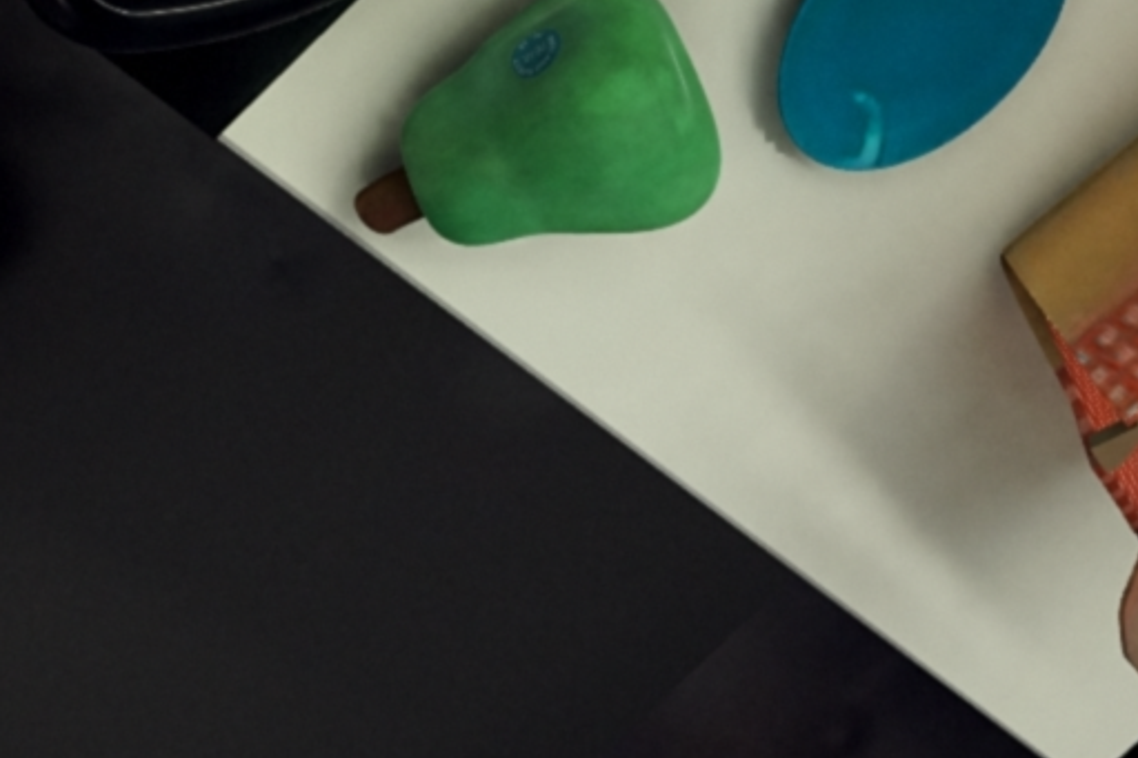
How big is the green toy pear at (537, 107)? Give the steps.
Physical span ≈ 7.9 cm
Edge pixels: (404, 119), (706, 94)
Span in the image = √((706 - 404)² + (119 - 94)²) = 303 px
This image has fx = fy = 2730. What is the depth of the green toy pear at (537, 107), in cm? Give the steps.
Distance from the camera = focal length × physical span / span in the image = 2730 × 7.9 / 303 = 71.2 cm
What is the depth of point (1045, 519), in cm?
101.9
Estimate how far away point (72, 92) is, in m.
1.64
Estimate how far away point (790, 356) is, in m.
0.88
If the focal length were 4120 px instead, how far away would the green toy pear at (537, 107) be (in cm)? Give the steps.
Distance from the camera = focal length × physical span / span in the image = 4120 × 7.9 / 303 = 107.4 cm
